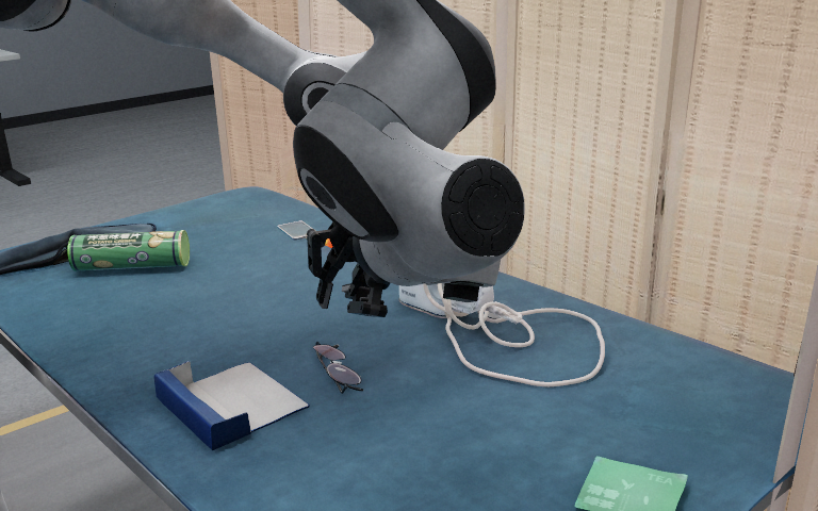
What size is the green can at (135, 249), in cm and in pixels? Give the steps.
Actual span ≈ 19.3 cm
Edge pixels: (68, 253), (177, 248)
Span in the image = √((177 - 68)² + (253 - 248)²) = 109 px
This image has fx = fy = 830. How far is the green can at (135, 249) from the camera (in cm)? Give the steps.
Depth = focal length × actual span / span in the image = 830 × 19.3 / 109 = 147.0 cm
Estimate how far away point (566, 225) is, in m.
1.692
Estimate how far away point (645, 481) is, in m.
0.873
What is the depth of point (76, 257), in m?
1.471
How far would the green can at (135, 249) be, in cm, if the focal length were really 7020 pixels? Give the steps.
Depth = focal length × actual span / span in the image = 7020 × 19.3 / 109 = 1243.0 cm
